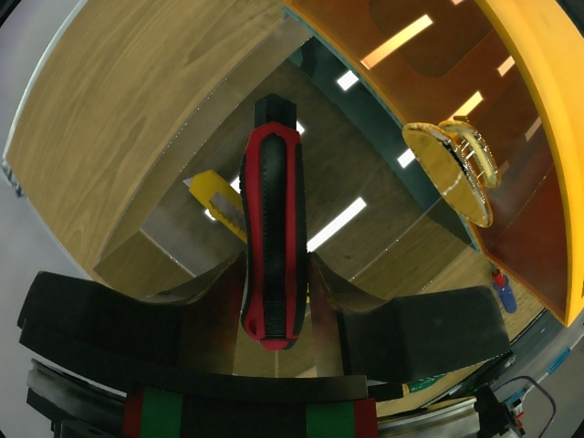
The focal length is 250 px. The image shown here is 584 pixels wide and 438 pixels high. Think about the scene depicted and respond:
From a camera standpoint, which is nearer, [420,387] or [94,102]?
[94,102]

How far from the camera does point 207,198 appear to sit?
0.529 feet

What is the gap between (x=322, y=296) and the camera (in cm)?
8.6

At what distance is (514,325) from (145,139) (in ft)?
1.732

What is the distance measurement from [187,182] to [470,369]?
475 mm

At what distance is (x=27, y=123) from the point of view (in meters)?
0.144

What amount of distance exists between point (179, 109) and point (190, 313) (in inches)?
5.96

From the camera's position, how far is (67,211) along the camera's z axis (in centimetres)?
18.0

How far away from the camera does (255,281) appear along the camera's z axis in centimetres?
13.8

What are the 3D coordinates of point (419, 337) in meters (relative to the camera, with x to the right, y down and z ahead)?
(0.017, 0.016, 0.029)

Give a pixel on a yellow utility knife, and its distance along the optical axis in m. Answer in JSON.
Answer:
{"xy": [229, 198], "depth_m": 0.161}

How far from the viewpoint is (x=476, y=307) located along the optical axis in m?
0.030

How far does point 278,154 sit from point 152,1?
0.571 ft

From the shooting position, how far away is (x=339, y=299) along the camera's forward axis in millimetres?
73

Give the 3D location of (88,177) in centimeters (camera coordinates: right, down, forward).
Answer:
(-18.0, -3.7, 17.1)

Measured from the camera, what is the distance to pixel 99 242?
19.2cm

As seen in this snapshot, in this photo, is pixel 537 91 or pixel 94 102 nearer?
pixel 537 91

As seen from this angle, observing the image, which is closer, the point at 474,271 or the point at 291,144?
the point at 291,144
